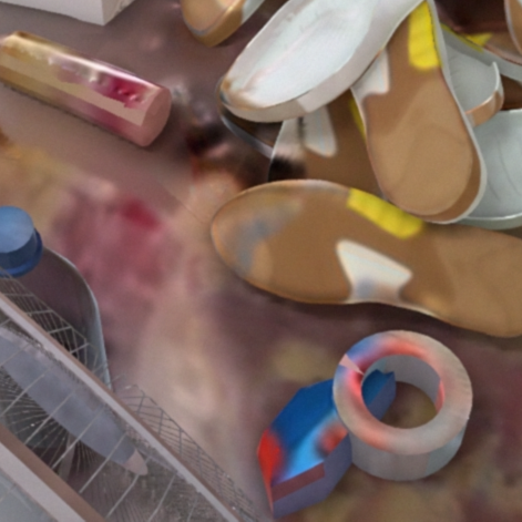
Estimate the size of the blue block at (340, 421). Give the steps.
Actual span ≈ 15.8 cm
Edges: (259, 445), (470, 385)
Span in pixels = √((470 − 259)² + (445 − 385)²) = 219 px
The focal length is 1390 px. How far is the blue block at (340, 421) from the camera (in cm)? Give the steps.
Depth = focal length × actual span ÷ span in pixels = 1390 × 15.8 ÷ 219 = 100.3 cm
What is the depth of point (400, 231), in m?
1.052
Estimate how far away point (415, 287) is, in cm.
104.8
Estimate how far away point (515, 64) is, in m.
1.092
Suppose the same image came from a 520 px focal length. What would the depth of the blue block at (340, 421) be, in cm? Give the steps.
Depth = focal length × actual span ÷ span in pixels = 520 × 15.8 ÷ 219 = 37.5 cm
